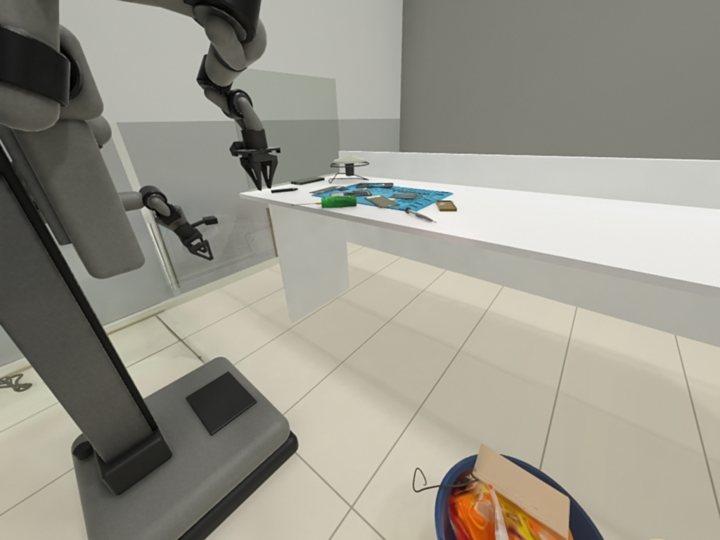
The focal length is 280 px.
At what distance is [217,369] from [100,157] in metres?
0.792

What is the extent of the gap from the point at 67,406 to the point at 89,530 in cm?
31.3

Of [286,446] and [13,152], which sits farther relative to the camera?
[286,446]

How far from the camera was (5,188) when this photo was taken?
453 millimetres

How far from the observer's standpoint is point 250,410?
2.915 ft

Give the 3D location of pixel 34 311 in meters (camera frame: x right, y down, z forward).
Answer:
(-0.594, 0.076, 0.514)

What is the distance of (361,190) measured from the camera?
1.155m

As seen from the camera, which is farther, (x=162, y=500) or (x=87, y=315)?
(x=162, y=500)

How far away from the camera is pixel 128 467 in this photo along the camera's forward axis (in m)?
0.687

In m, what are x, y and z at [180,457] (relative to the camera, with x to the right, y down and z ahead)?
(-0.489, 0.510, 0.769)

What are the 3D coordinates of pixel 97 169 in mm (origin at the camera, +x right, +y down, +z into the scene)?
(-466, -178, 501)

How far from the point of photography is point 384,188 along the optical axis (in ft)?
3.829

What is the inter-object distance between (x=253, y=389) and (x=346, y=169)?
985 mm

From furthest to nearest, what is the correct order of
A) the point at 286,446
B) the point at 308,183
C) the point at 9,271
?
the point at 308,183, the point at 286,446, the point at 9,271

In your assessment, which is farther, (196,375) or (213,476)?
(196,375)

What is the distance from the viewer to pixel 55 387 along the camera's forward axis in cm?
56.5

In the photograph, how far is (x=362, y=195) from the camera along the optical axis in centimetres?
105.0

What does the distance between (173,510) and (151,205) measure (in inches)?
31.89

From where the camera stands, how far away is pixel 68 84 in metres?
0.399

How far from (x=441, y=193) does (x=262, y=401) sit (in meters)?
0.959

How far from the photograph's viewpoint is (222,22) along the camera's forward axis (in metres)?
0.356

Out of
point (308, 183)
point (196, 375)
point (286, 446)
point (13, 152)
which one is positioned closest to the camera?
point (13, 152)

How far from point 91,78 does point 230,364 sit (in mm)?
922
